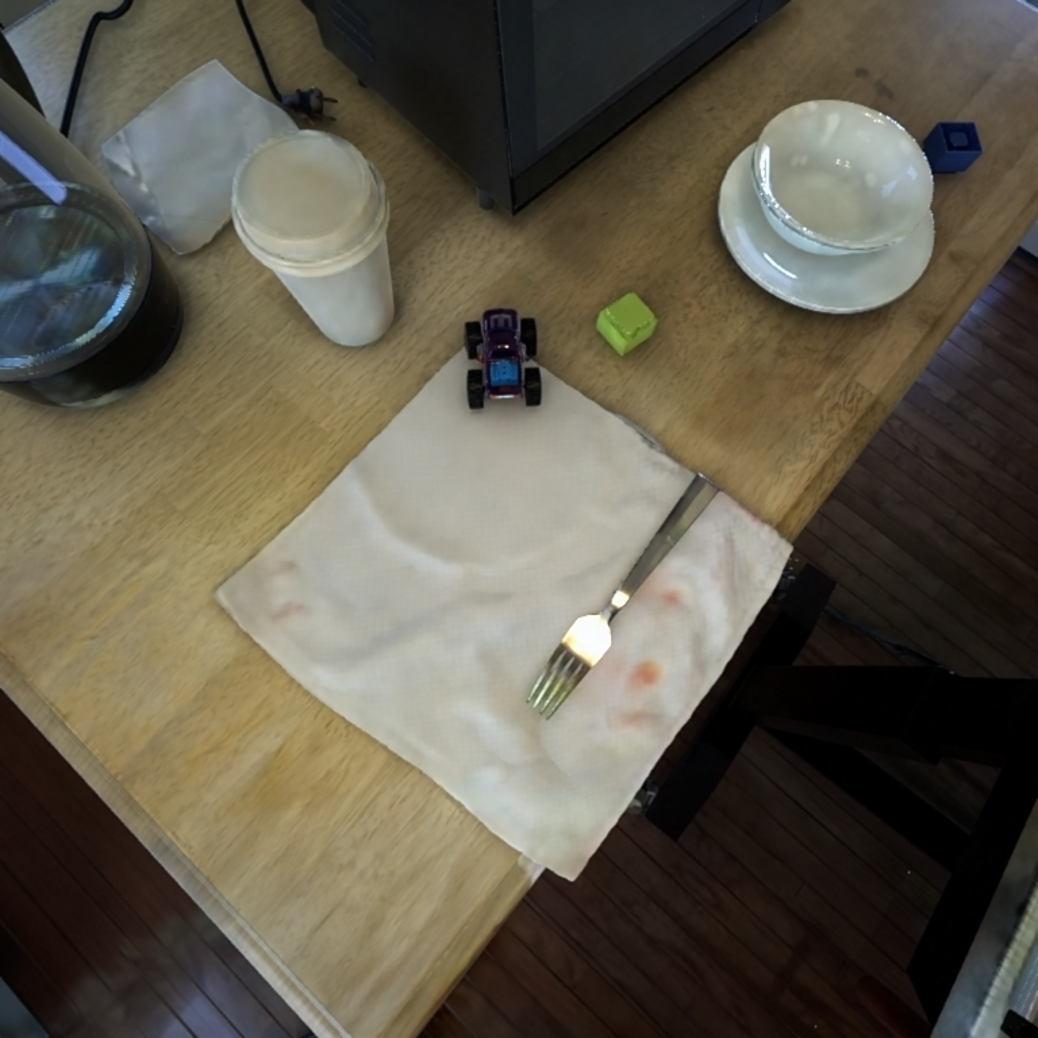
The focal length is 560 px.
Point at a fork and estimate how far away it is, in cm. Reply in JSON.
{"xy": [589, 642], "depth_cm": 37.3}
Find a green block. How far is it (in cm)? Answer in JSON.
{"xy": [621, 325], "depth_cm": 41.2}
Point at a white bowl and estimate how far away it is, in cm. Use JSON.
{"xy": [865, 160], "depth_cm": 45.7}
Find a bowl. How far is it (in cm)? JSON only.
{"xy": [800, 238], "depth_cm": 41.6}
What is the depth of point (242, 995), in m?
1.078
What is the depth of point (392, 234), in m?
0.454
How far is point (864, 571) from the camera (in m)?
1.334
